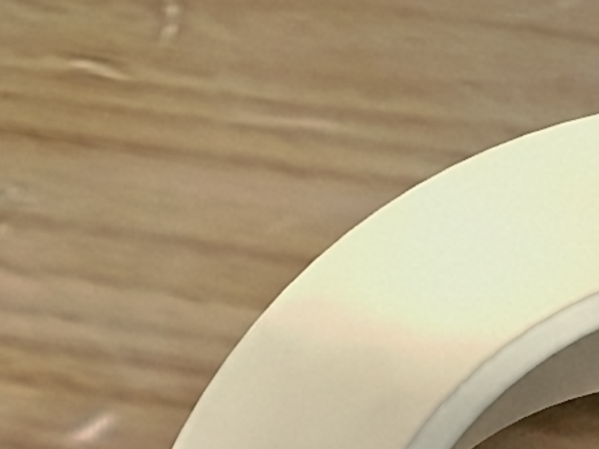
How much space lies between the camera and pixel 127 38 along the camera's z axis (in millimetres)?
162

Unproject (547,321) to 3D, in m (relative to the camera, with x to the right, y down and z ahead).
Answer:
(0.020, 0.008, 0.093)

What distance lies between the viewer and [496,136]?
16.0 cm

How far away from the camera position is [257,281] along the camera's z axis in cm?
14.5

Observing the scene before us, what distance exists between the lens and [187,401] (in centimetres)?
13.6

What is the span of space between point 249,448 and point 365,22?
9.5 cm

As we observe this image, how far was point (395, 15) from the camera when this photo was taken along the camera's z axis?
168 mm

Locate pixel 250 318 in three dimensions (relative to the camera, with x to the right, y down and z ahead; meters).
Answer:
(-0.006, 0.012, 0.142)

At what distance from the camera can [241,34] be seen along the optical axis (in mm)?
164

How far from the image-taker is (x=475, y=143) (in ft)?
0.522

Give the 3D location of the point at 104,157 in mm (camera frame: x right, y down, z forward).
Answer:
(-27, -9, 152)

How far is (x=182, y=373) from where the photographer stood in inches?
5.42

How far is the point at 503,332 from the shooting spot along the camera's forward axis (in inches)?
3.63
